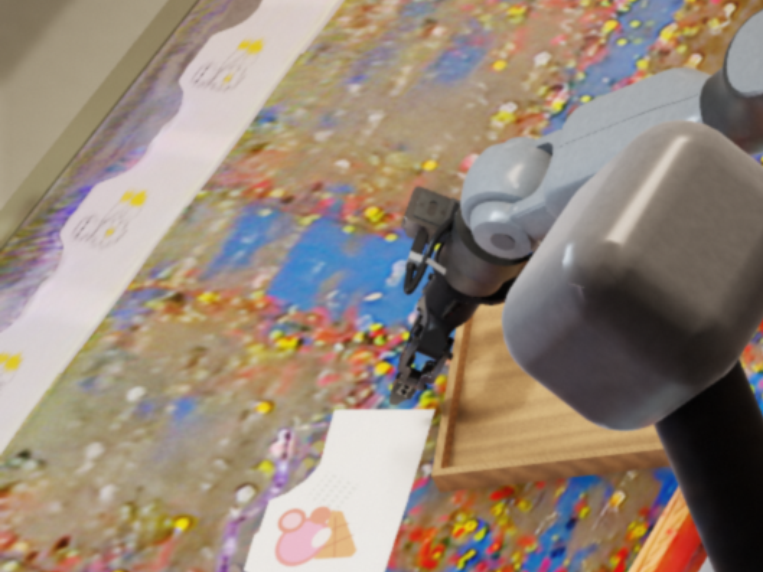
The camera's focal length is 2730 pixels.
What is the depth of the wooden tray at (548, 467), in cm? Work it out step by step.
Actual size ~ 21.2 cm
Opposite edges: (443, 479), (663, 454)
Apparent size = sqrt((663 - 443)**2 + (479 - 454)**2) = 221 px
Distance = focal length * actual size / apparent size = 2730 * 21.2 / 221 = 261.9 cm
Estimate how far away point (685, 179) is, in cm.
151.7
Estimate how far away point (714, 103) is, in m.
2.128
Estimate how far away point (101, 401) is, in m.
2.791
